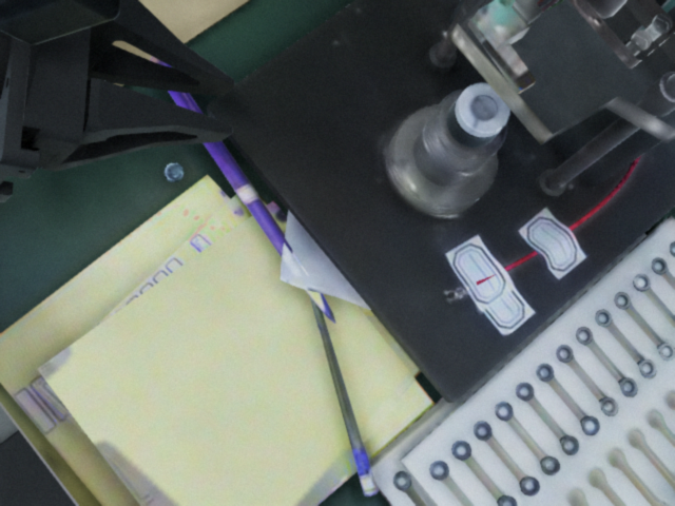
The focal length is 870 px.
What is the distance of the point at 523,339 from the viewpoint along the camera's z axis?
0.47 meters

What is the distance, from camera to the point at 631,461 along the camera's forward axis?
46.5 centimetres

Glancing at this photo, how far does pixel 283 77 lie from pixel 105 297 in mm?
153

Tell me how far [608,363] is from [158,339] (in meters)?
0.24

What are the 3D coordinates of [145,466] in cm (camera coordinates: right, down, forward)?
(-9.4, 10.4, 42.6)

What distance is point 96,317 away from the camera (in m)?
0.45

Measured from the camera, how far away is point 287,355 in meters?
0.46

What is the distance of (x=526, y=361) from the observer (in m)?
0.47

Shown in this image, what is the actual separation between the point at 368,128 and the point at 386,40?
0.06m

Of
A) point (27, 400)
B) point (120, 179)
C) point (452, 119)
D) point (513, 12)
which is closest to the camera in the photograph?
point (513, 12)

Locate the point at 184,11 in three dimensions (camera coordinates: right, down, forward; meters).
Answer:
(-0.088, -0.138, 0.499)

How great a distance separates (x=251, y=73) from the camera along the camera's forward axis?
482mm

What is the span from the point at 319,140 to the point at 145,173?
0.317 ft

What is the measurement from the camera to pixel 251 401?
0.45m

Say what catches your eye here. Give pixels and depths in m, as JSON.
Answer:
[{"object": "yellow sheet", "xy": [220, 218], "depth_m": 0.472}, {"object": "white scrap", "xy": [314, 261], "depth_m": 0.466}, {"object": "purple pen", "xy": [225, 163], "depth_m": 0.470}, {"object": "white tray", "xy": [627, 438], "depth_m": 0.467}]

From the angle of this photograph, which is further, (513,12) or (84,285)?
(84,285)

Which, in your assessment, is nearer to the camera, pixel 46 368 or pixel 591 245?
pixel 46 368

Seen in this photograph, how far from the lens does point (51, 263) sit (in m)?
0.46
